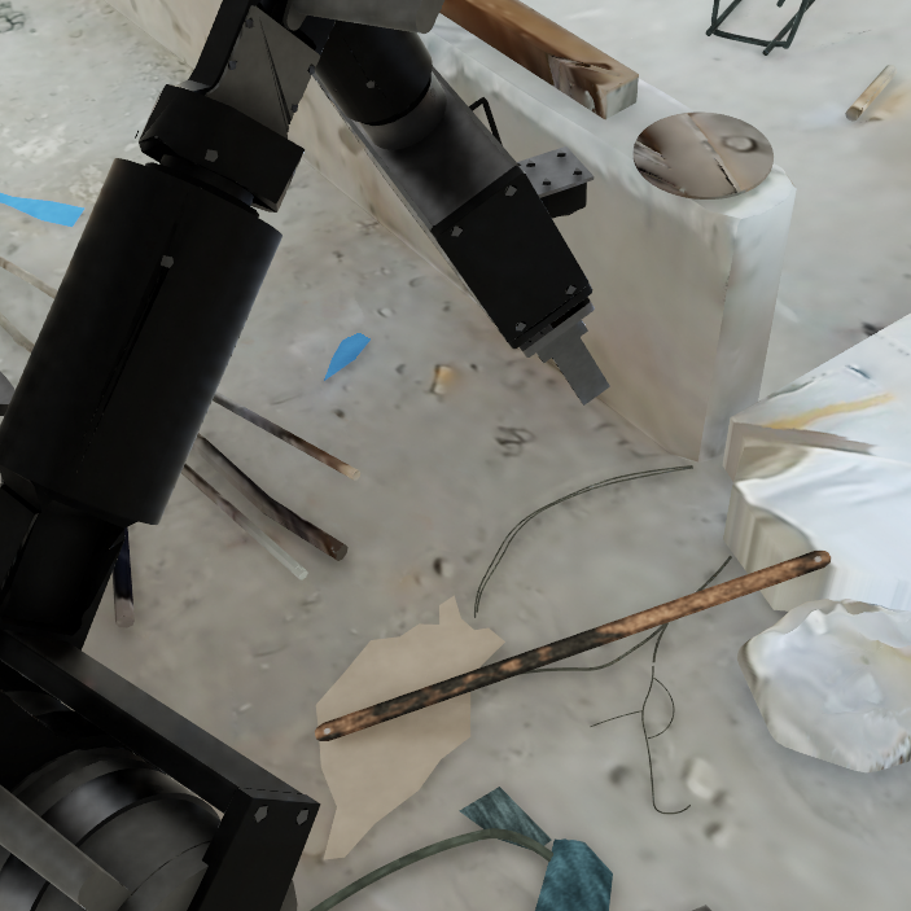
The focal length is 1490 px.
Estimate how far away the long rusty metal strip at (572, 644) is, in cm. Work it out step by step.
True size ≈ 31.0 cm
Endpoints: (314, 735), (830, 555)
Size in the image = √((830 − 314)² + (735 − 555)²) = 546 px
Distance = focal length × true size / size in the image = 1490 × 31.0 / 546 = 84.6 cm
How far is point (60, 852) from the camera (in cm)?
40.7
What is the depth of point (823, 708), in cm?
80.9
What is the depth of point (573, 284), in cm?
64.3
